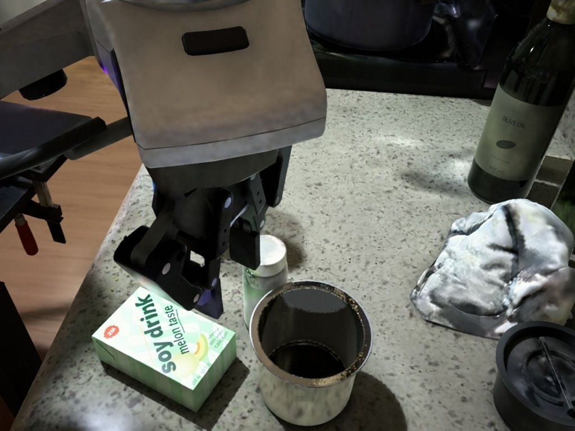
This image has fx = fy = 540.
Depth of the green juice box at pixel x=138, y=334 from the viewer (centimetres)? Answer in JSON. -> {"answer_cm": 47.6}
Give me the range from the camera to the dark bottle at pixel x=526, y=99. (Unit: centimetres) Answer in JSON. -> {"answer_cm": 59.2}
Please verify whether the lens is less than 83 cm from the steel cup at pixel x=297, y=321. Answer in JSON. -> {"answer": true}
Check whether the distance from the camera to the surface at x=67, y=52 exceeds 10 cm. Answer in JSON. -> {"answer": true}
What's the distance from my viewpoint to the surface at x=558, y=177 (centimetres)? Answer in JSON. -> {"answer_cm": 74.3}
